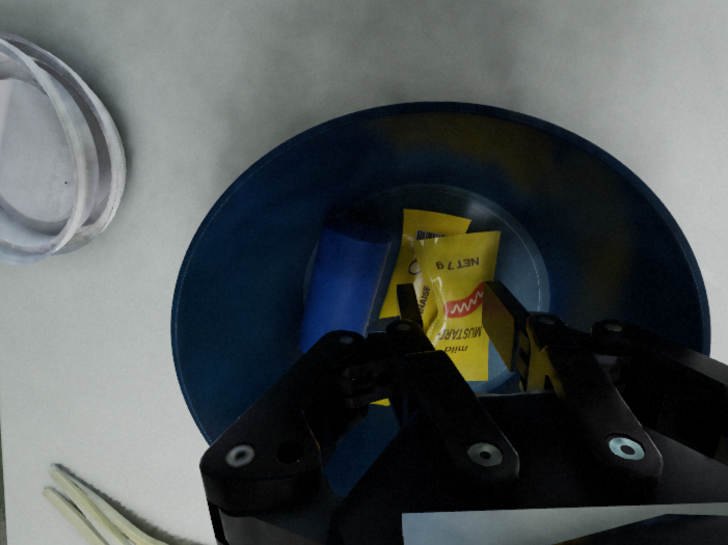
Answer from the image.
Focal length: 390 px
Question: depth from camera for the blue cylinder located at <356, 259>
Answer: Roughly 15.6 cm

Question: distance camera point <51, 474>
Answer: Roughly 27.1 cm

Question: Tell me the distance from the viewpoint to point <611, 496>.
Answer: Roughly 6.9 cm

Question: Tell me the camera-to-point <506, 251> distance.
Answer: Roughly 17.6 cm

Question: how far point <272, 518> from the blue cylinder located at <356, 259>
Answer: Roughly 9.7 cm

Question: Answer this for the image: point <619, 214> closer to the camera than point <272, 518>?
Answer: No

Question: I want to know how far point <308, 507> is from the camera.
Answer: Roughly 7.8 cm

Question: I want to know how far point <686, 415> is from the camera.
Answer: Roughly 10.5 cm

